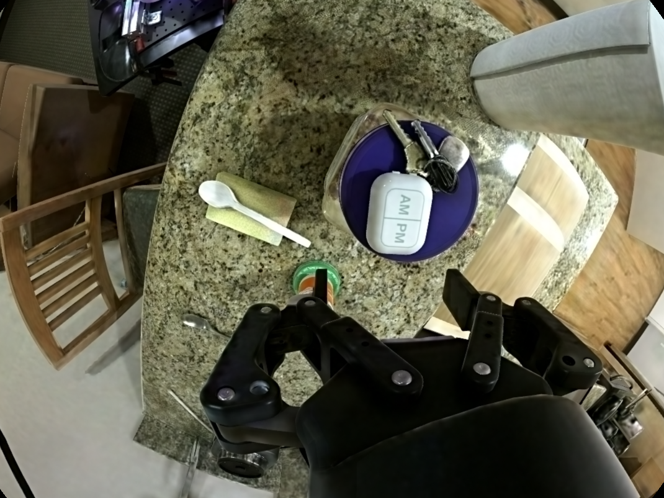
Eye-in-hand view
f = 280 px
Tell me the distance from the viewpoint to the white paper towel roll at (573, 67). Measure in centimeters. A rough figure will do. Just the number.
14
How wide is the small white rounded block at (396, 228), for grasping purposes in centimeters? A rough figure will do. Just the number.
4
